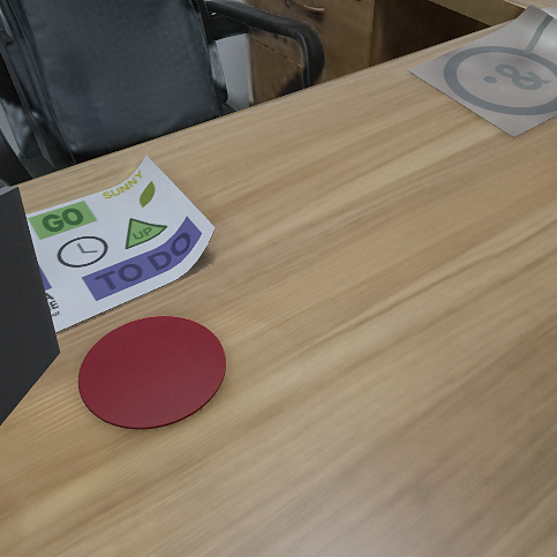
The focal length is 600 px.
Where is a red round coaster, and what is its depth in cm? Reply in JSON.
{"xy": [140, 368], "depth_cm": 36.6}
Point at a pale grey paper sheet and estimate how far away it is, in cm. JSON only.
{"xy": [492, 77], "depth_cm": 67.0}
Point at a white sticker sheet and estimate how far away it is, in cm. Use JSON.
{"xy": [126, 219], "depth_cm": 47.0}
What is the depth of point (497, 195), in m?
0.514
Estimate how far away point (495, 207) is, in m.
0.502
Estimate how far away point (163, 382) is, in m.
0.360
